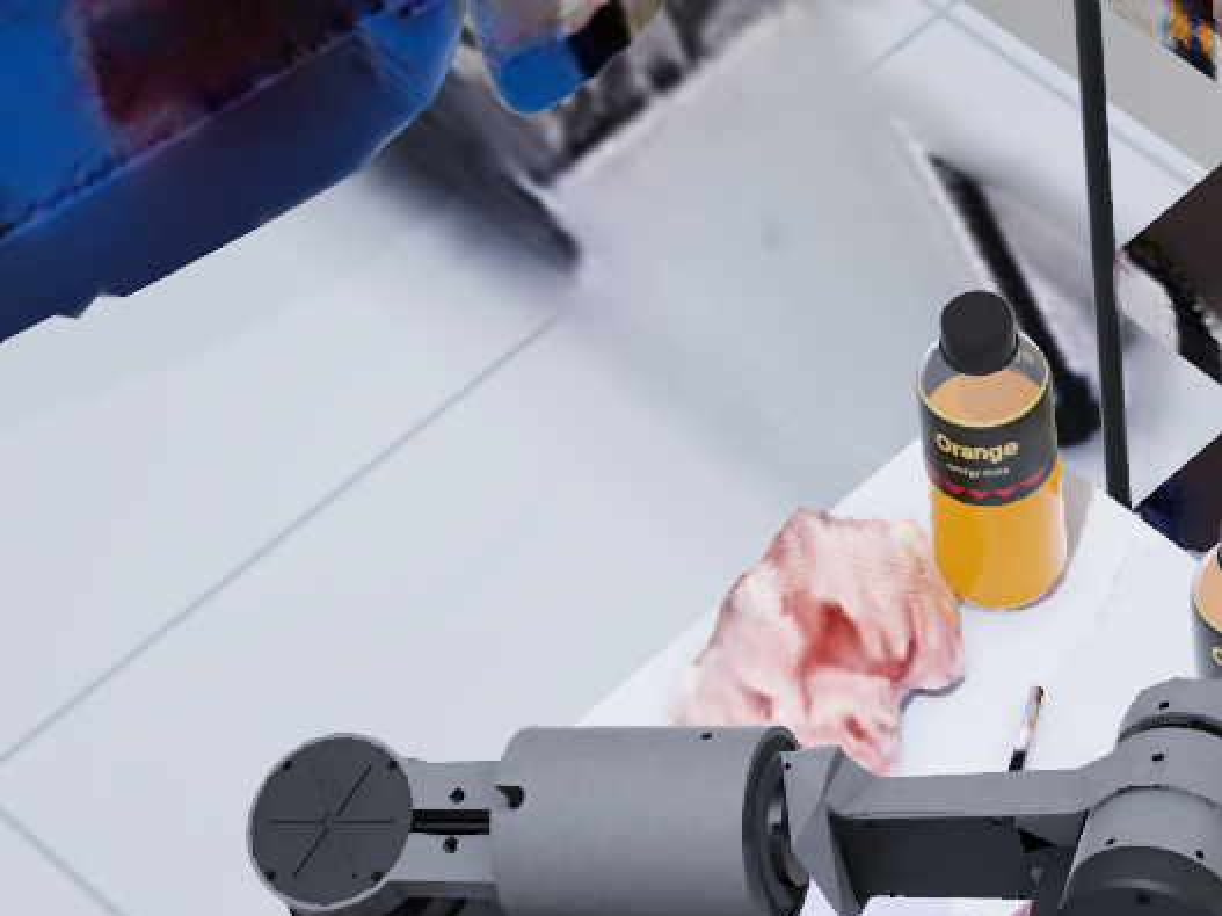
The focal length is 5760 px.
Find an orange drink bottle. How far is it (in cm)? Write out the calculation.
Pixel: (991, 483)
Opposite edges: (925, 478), (1059, 466)
Apparent span = sqrt((1059 - 925)^2 + (478 - 466)^2) = 135 px
Actual span ≈ 5.6 cm
Depth = focal length * actual span / apparent span = 5760 * 5.6 / 135 = 238.9 cm
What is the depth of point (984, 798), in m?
1.91
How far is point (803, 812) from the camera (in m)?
1.92
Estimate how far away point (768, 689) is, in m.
2.41
